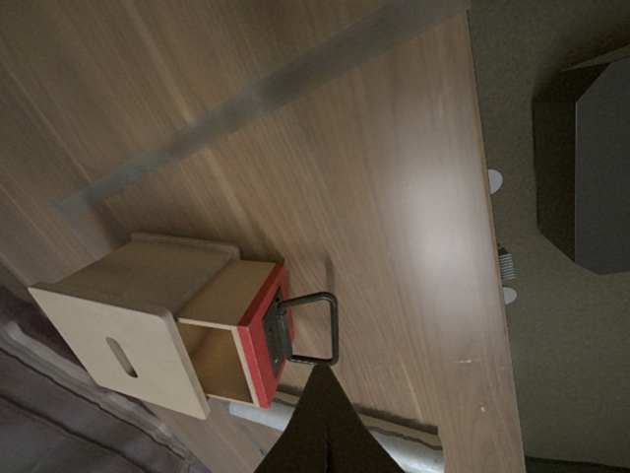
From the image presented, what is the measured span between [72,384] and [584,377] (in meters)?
2.04

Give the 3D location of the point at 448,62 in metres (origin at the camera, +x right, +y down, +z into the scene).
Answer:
(0.086, -0.112, 0.159)

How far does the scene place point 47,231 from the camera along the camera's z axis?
36.3 cm

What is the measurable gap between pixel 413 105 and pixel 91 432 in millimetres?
800

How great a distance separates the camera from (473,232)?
0.20 meters

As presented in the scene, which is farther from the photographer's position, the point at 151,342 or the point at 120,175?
the point at 120,175

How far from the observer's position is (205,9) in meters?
0.18

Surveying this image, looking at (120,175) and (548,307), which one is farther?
(548,307)

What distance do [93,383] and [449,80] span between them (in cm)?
79.1

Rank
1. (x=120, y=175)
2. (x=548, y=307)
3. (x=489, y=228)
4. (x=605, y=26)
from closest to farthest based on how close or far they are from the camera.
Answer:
(x=489, y=228) → (x=120, y=175) → (x=605, y=26) → (x=548, y=307)

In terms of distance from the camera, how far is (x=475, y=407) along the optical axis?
0.30 metres

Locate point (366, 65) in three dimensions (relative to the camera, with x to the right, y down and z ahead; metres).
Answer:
(0.036, -0.119, 0.171)

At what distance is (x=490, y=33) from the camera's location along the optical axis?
29.95 inches

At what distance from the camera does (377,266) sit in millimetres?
244

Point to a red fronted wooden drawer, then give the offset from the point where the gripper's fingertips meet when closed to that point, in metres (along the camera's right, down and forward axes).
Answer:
(252,298), offset (-0.058, 0.007, 0.138)

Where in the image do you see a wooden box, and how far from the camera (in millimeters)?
(123, 329), 209 millimeters

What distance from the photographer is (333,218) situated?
23.2 centimetres

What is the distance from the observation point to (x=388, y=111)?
0.18 m

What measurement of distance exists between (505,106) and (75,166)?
1132 mm
